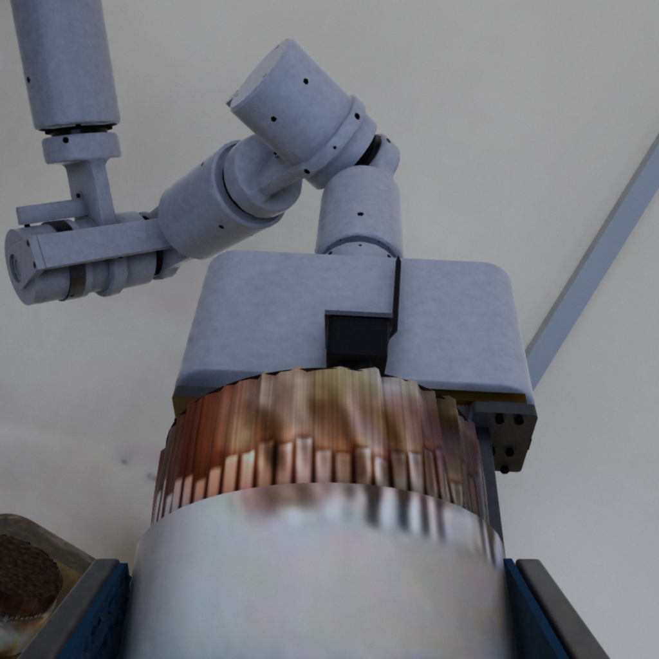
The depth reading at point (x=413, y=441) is 7 inches.
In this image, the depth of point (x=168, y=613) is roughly 6 inches.
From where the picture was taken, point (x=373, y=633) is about 5 inches away.
